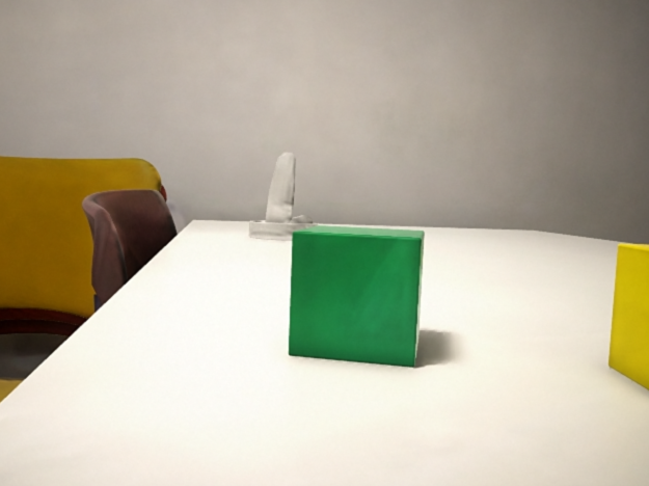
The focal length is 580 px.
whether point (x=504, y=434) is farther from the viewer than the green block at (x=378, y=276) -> No
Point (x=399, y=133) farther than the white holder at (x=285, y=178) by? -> 52.9 centimeters
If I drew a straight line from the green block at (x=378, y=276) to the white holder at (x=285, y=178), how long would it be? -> 59.1 centimeters
